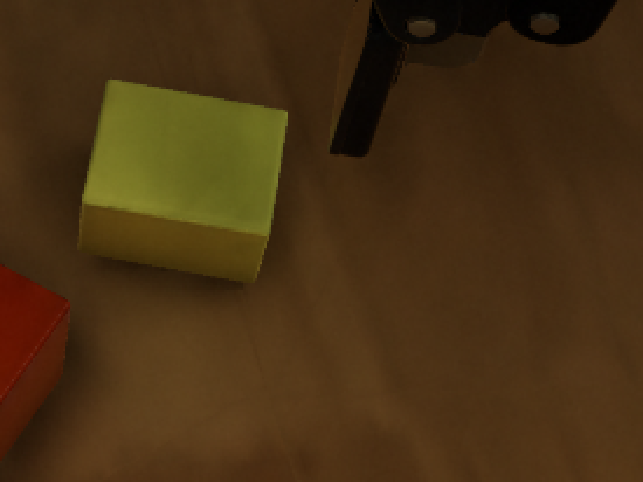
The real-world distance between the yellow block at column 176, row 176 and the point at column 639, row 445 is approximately 9.9 cm.
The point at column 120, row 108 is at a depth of 43.2 cm.
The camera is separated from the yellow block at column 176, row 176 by 42.6 cm.
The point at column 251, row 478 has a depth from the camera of 43.0 cm.
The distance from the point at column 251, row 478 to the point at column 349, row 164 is 7.1 cm.
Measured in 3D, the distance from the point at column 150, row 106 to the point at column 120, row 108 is 0.6 cm.
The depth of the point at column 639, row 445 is 44.5 cm.
